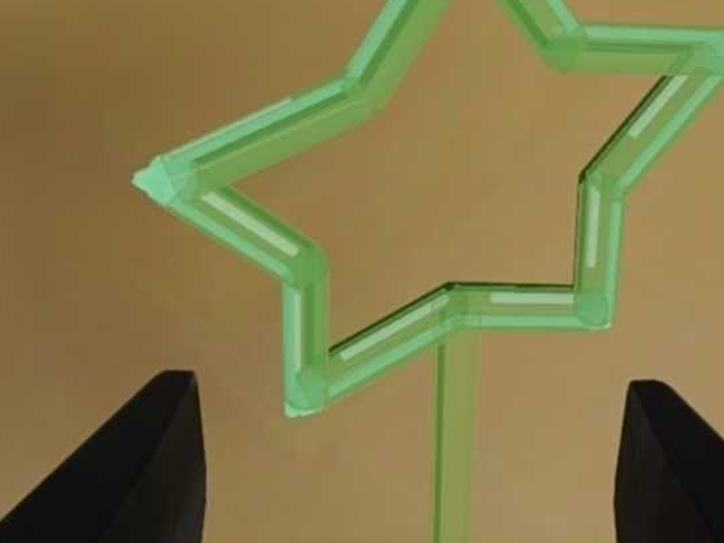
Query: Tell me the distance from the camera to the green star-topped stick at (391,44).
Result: Looks like 8.3 centimetres.
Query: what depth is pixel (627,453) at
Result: The camera is 10.9 centimetres from pixel (627,453).
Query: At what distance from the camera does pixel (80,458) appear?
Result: 9.1 centimetres, roughly.
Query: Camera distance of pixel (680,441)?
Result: Looks like 9.4 centimetres.
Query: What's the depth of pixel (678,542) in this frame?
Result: Looks like 8.9 centimetres.
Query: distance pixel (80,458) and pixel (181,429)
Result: Best guess: 1.3 centimetres.
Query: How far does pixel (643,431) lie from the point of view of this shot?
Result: It's 10.1 centimetres away.
